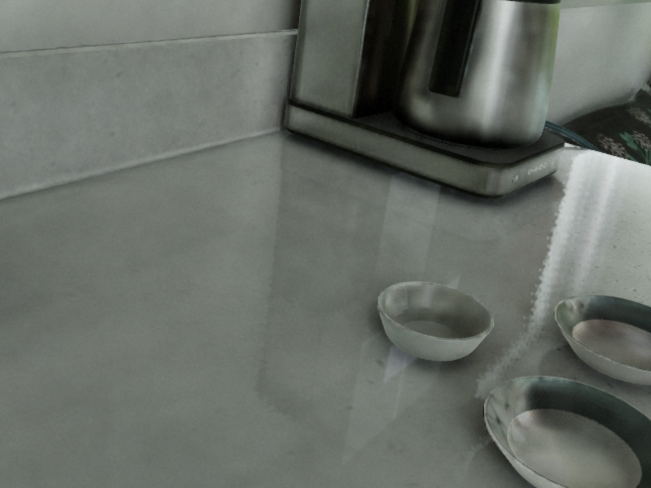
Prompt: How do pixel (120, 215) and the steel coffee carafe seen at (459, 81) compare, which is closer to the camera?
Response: pixel (120, 215)

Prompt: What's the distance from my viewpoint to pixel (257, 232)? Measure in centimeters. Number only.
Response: 56.3

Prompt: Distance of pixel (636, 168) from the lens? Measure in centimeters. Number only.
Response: 86.5

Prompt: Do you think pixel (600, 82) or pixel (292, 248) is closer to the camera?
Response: pixel (292, 248)

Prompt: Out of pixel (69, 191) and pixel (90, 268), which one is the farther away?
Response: pixel (69, 191)

